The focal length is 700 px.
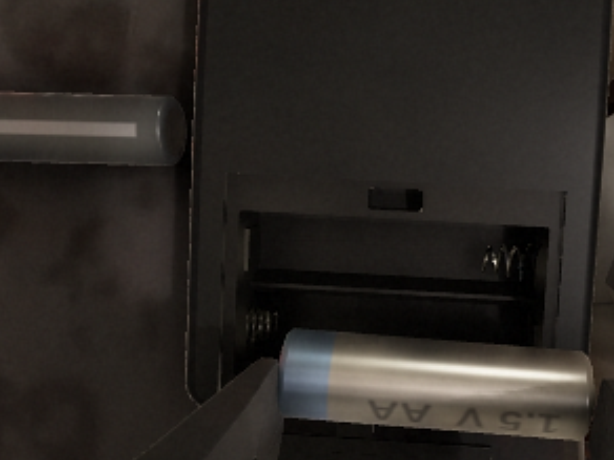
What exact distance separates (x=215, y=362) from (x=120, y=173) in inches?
2.00

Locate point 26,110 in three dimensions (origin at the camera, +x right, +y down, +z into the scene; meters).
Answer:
(-0.053, -0.024, 0.149)

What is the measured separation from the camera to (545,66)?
0.389ft

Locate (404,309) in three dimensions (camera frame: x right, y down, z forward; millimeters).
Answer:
(21, 16, 144)

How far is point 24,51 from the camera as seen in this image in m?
0.162

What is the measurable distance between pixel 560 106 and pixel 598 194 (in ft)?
0.057

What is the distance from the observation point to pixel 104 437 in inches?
6.66

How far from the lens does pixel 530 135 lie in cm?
12.0

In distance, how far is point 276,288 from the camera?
0.145 meters

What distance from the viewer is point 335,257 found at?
5.75 inches

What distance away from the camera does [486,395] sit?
104 millimetres

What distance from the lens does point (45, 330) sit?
0.169 metres

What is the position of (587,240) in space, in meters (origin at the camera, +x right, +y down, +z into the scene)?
(0.051, 0.002, 0.120)

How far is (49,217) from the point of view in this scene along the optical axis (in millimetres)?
165
